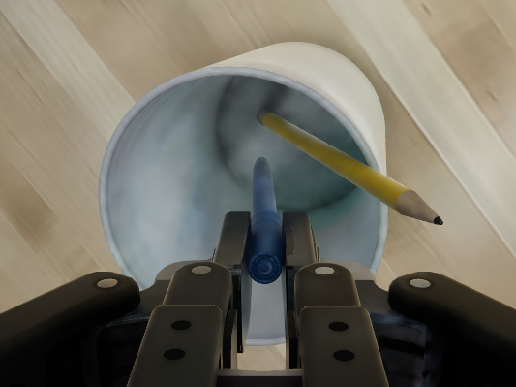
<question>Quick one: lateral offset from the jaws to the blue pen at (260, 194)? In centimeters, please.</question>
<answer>left: 0.2 centimeters</answer>
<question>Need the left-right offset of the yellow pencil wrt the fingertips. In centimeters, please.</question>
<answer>right: 1.4 centimeters</answer>
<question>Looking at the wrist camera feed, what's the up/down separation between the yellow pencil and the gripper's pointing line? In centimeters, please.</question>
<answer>up: 0.8 centimeters</answer>
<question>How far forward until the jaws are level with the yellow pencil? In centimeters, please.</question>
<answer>about 8.3 centimeters</answer>
